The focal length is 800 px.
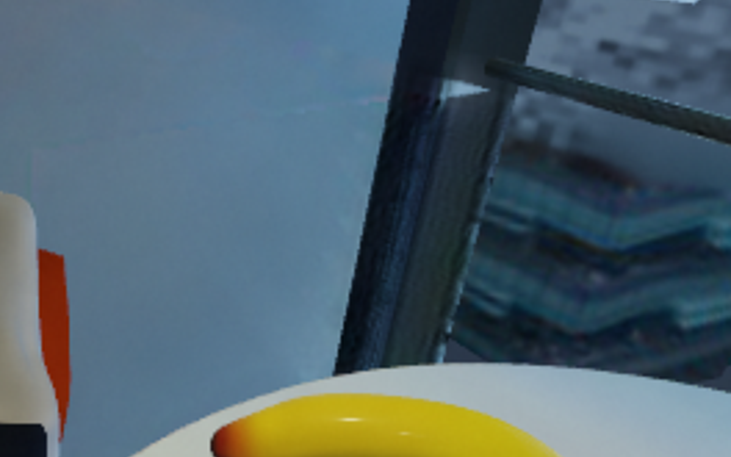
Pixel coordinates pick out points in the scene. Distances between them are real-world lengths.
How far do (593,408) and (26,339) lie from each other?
65.4cm

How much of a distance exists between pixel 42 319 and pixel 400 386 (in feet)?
1.725

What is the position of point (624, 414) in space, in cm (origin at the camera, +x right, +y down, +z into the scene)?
(21.1, 15.6, 69.6)

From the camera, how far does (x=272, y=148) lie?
4.745 feet

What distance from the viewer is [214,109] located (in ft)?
4.448

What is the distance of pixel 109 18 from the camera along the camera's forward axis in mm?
1204

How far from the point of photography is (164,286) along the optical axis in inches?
55.88

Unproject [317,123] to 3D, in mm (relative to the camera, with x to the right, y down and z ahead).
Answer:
(-93, -191, 1481)

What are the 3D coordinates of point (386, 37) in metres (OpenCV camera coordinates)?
(0.030, -0.342, 1.499)

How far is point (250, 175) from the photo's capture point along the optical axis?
1.440m

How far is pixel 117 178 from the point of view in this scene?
4.258 ft

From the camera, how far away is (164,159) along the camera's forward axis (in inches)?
52.54

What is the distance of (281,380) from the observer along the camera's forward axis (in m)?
1.654

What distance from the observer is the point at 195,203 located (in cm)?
139.6

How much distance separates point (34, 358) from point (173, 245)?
134.0cm
